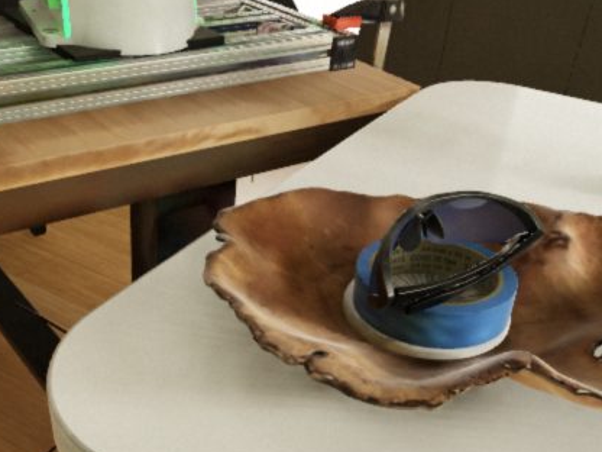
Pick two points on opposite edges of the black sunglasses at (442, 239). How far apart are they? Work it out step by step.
Physical span ≈ 6.0 cm
Endpoints: (420, 200), (469, 289)
Span in the image = √((469 − 420)² + (289 − 200)²) = 102 px
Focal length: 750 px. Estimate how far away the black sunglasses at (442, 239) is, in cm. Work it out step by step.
Depth = focal length × physical span / span in the image = 750 × 6.0 / 102 = 44.1 cm
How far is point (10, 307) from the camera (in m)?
1.51
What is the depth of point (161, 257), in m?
0.80
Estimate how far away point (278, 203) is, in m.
0.52
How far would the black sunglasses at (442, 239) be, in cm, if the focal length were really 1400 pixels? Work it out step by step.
Depth = focal length × physical span / span in the image = 1400 × 6.0 / 102 = 82.4 cm
